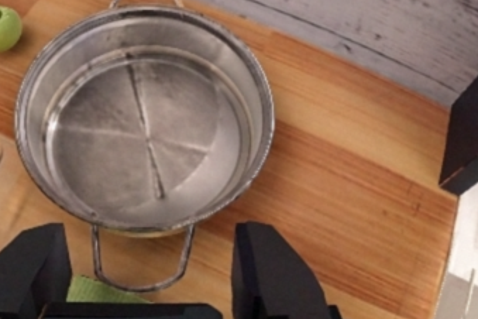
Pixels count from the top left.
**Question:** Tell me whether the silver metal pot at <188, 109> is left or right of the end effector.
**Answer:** right

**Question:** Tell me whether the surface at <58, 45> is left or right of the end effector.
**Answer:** left

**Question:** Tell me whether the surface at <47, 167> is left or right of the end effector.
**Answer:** left

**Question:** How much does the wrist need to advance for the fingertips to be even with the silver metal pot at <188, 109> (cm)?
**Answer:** 7.6cm

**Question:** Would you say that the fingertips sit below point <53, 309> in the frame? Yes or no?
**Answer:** no

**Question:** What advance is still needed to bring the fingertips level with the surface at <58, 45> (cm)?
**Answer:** 7.2cm

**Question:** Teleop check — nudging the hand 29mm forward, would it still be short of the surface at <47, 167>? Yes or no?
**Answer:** yes

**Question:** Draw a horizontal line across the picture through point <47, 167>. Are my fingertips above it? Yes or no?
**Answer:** no

